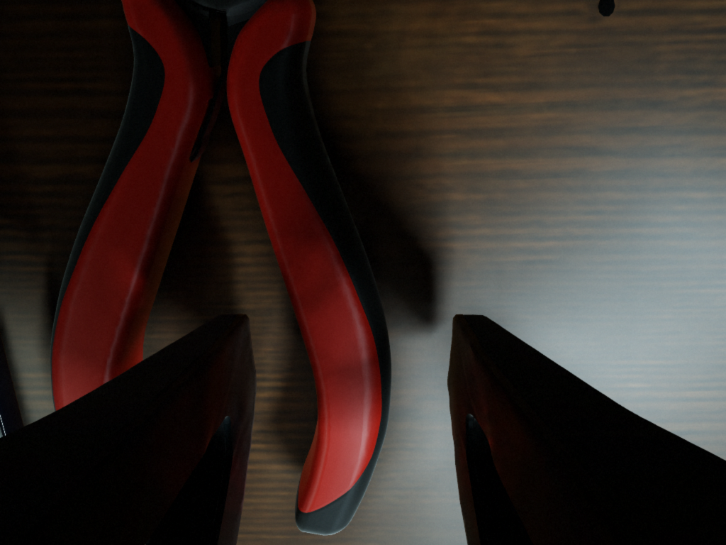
the small red pliers at column 324, row 307 depth estimate	70 millimeters
sensor-to-spot at column 691, row 416 distance	95 millimeters
depth of the spot at column 692, row 231	80 millimeters
camera-to-spot at column 336, row 29 distance	68 millimeters
spatial distance the spot at column 691, row 416 to the small red pliers at column 324, row 307	72 millimeters
range to the spot at column 479, row 34	68 millimeters
